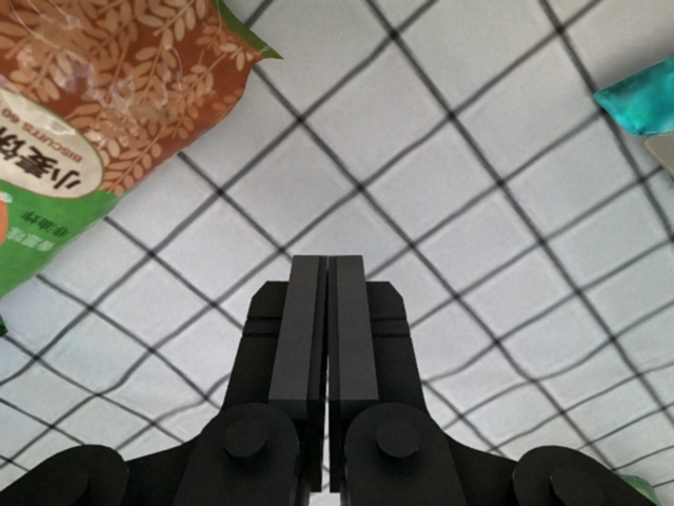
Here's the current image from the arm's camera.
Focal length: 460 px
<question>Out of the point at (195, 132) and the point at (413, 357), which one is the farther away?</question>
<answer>The point at (195, 132).</answer>
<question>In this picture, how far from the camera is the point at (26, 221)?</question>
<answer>0.182m.</answer>
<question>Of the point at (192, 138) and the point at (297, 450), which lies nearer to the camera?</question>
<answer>The point at (297, 450).</answer>
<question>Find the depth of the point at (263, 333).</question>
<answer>0.076m.</answer>
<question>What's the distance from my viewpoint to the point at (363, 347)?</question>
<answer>0.068m.</answer>
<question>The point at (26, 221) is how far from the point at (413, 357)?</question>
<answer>0.177m.</answer>
